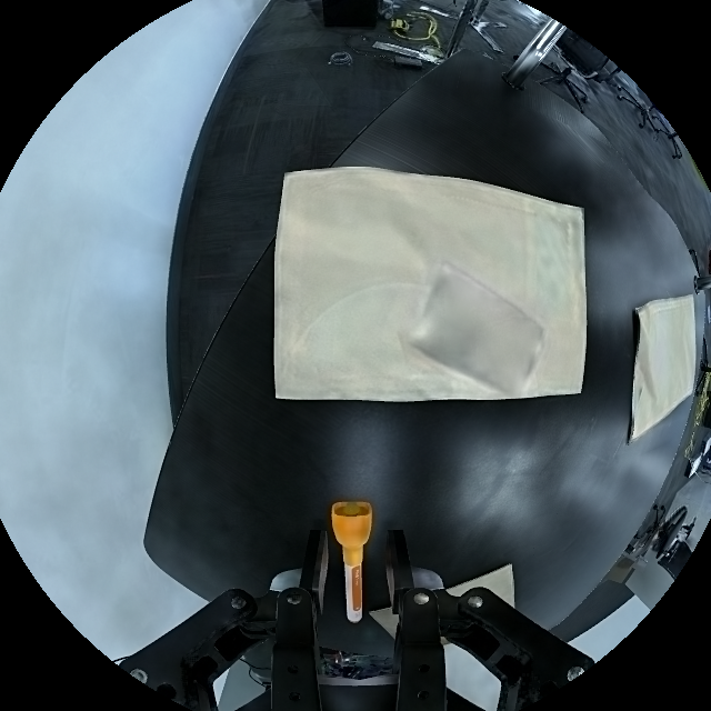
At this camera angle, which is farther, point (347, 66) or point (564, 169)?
point (347, 66)

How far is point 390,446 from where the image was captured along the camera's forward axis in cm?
11.9

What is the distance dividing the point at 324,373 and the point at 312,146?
1.348m

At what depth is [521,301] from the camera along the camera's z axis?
0.364ft

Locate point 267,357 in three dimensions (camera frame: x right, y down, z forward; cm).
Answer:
(-3.9, 0.1, 11.5)

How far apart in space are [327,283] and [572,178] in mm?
172

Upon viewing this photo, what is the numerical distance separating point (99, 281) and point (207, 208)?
667 millimetres

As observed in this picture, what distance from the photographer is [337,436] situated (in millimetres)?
119

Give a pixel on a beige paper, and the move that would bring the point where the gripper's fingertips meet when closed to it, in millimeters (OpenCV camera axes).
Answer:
(653, 318), offset (223, -120, 1)

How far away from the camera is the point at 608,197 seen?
4.14 inches

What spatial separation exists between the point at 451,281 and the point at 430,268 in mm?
11

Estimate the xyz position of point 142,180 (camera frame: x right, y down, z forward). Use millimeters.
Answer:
(-801, -658, 633)

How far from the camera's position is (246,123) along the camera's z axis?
3.166 feet

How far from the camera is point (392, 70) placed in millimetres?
935

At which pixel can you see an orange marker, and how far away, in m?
[353, 577], 0.117 m

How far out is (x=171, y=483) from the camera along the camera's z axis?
0.122 metres

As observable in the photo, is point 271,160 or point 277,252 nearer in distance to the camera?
point 277,252

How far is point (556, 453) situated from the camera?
0.122m

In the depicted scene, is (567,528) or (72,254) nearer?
(567,528)
